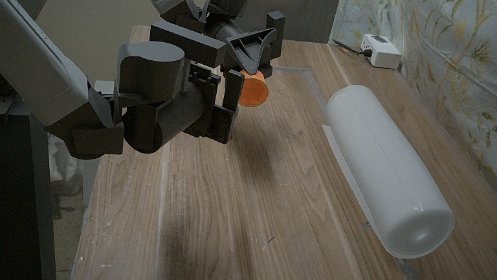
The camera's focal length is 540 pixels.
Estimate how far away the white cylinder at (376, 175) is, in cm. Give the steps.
Real size ≈ 13.1 cm
Endpoints: (352, 190), (416, 153)
Size in the image = sqrt((416 - 352)^2 + (190 - 153)^2) = 74 px
Depth = focal length * real size / size in the image = 540 * 13.1 / 74 = 95.6 cm
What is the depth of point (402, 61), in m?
1.493
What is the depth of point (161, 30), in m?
0.638
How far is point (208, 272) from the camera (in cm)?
74.1
